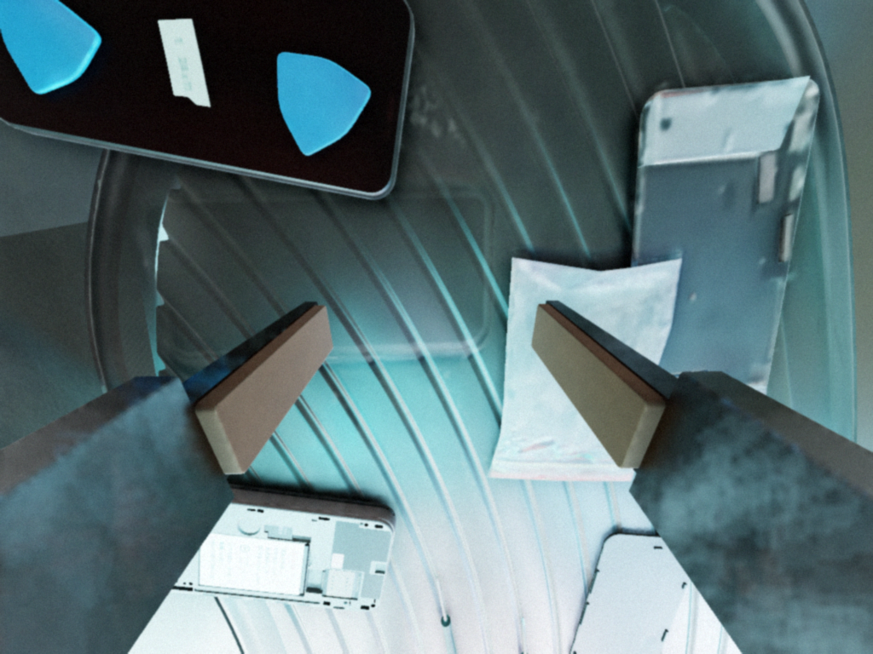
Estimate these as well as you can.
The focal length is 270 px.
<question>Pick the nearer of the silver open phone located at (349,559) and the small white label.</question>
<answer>the small white label</answer>
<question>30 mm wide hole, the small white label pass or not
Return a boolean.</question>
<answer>true</answer>
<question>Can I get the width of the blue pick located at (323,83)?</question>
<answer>roughly 28 mm</answer>
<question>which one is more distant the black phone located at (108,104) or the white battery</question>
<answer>the white battery</answer>
